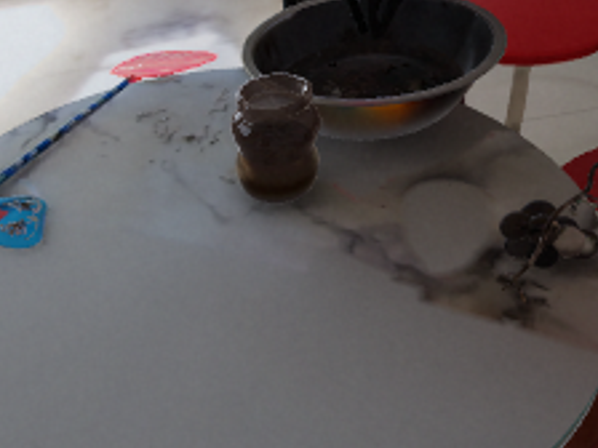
Question: Estimate depth: the point at (455, 62). [mm]
Answer: approximately 969 mm

Question: For this photo, is the point at (9, 236) or the point at (492, 46) closer to the camera?
Answer: the point at (9, 236)

Question: What is the depth value of the point at (340, 44)? [mm]
Answer: approximately 1023 mm

Question: Depth estimate for the point at (305, 46), please. [mm]
Answer: approximately 1007 mm

Question: Is the point at (551, 36) nearer the camera than the point at (468, 57), or is it the reverse?
Answer: the point at (468, 57)

Question: Measure how far the point at (305, 46) and the point at (551, 36) are from each other. [mm]
Answer: approximately 478 mm

